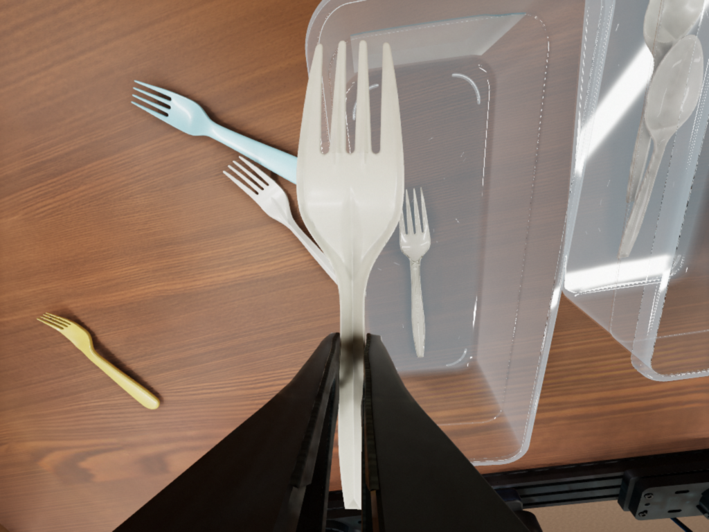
Prompt: Camera distance of point (17, 340)?
(a) 12 inches (b) 20 inches (c) 7 inches (d) 34 inches
Response: a

Prompt: Distance, the white fork at (368, 187) to the cream yellow fork at (145, 397)?
(a) 16 inches (b) 26 inches
Response: a

Prompt: Can you tell if the white fork at (368, 187) is closer to the camera than the cream yellow fork at (145, 397)?
(a) No (b) Yes
Response: b

Prompt: I want to know how far the light blue fork at (190, 116) is from the camera.
(a) 5 inches (b) 9 inches (c) 3 inches (d) 14 inches
Response: b

Prompt: Give me the depth of point (253, 231).
(a) 1 inch (b) 2 inches (c) 5 inches (d) 10 inches
Response: d

Prompt: Pick the farther one: point (39, 489) or point (43, 59).
(a) point (39, 489) (b) point (43, 59)
Response: a

